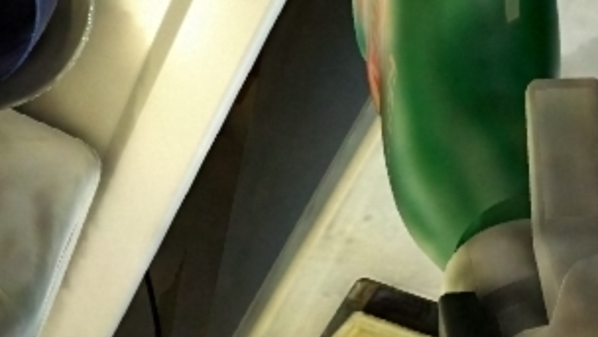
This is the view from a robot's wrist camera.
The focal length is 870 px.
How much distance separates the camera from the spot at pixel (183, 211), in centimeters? The depth is 147.3 cm.
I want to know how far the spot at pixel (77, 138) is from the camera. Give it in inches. The spot at pixel (77, 138) sits about 18.6 in away.
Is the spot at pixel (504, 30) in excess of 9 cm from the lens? Yes.
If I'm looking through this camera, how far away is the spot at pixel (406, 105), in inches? That's 8.5 in.
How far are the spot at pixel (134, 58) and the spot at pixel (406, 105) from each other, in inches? Estimated: 10.2 in.
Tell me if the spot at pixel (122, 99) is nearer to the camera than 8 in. No.
